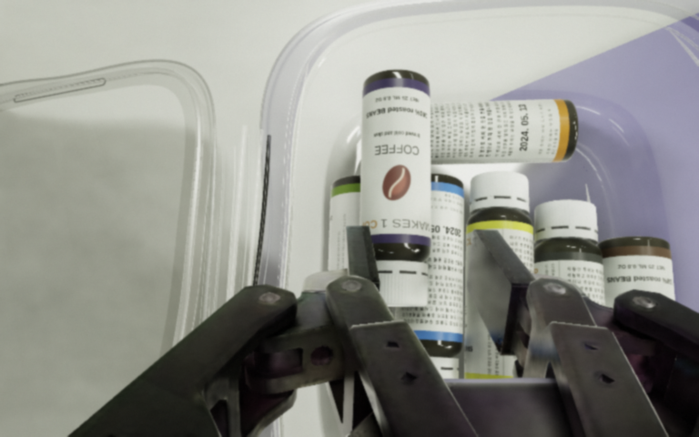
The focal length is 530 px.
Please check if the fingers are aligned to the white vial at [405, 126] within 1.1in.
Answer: no
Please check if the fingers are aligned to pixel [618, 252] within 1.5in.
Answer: no
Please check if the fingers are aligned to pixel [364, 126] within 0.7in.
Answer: no
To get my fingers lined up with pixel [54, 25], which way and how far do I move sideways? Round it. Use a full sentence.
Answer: Centering the tool tip on pixel [54, 25] calls for a sideways translation of 6in to the left.
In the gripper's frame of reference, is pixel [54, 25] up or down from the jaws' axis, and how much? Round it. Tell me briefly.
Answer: You'd move 3in up.
